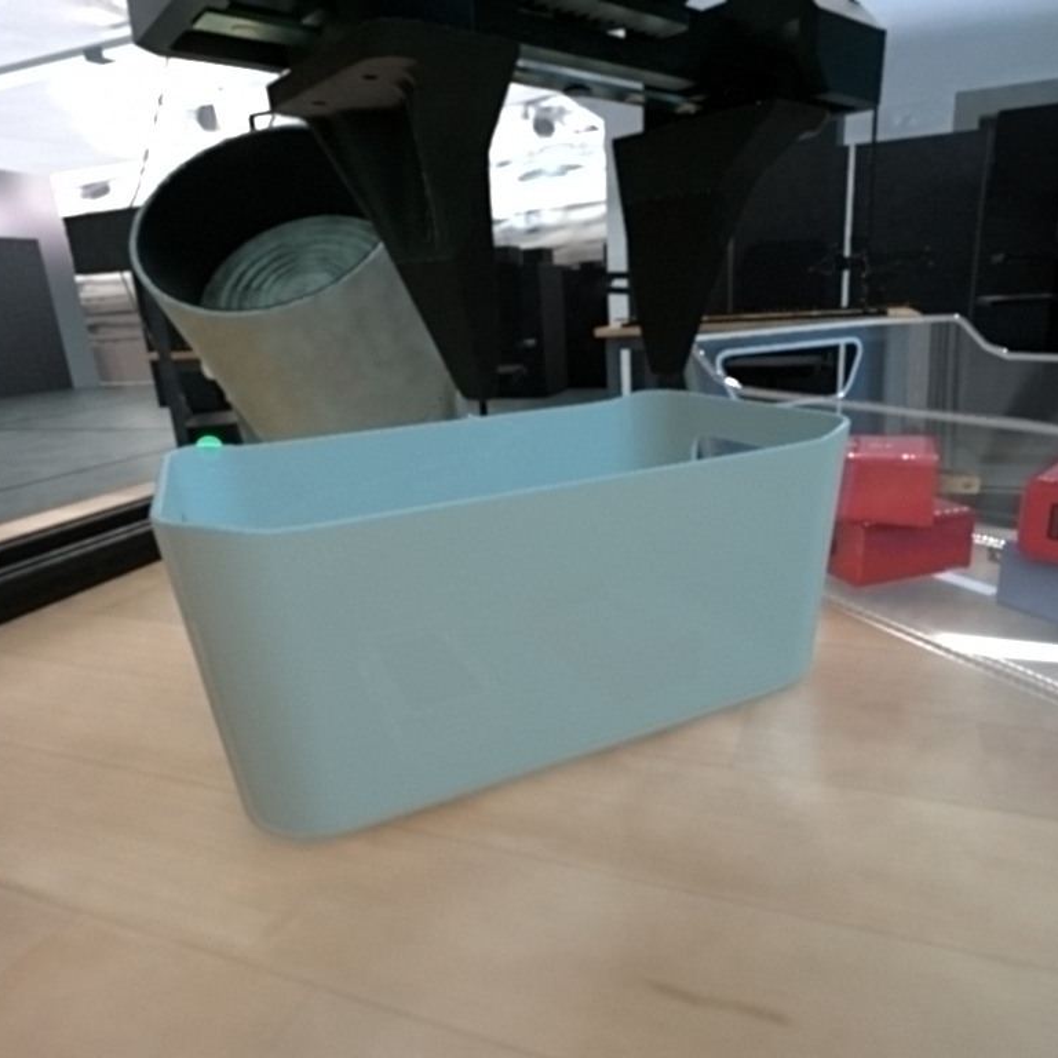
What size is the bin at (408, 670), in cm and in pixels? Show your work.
Real size ≈ 17.5 cm
Edge pixels: (193, 650), (824, 574)
Apparent size = √((824 − 193)² + (650 − 574)²) = 636 px
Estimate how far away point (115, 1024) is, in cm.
14.5
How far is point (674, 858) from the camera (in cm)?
17.9
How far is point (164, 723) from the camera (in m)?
0.253
